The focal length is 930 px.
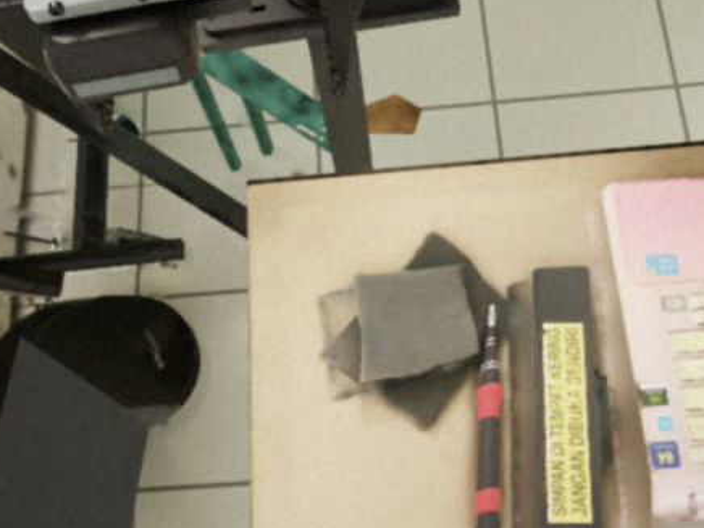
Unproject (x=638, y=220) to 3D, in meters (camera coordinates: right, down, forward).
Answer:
(0.202, -0.031, 0.655)

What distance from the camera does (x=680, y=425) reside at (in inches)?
23.44

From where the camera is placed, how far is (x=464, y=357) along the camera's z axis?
630 mm

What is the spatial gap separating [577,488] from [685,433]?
0.077 m

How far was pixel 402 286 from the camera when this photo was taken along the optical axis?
2.139ft

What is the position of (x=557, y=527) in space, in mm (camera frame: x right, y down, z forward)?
(128, 164, 582)

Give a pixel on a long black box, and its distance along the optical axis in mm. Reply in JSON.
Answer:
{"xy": [565, 367], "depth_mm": 617}

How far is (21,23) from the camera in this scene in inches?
12.34

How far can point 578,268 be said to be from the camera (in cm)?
64.0

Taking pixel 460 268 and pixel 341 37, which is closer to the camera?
pixel 341 37

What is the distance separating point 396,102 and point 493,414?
0.678m

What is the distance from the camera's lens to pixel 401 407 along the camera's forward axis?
2.076 ft

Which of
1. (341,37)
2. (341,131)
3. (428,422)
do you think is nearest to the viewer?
(341,37)

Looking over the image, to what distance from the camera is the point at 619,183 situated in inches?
26.31

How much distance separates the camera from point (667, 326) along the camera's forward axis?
622mm

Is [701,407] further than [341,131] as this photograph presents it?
No

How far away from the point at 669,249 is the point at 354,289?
0.220 metres

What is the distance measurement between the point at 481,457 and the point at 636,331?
0.440 ft
